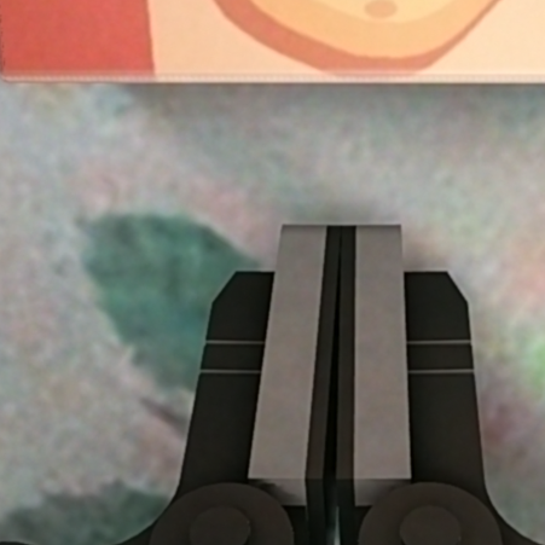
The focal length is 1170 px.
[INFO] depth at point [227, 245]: 17.2 cm
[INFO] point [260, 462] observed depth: 10.7 cm
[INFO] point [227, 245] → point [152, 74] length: 5.4 cm
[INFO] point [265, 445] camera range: 10.8 cm
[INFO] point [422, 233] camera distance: 16.8 cm
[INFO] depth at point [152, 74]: 12.1 cm
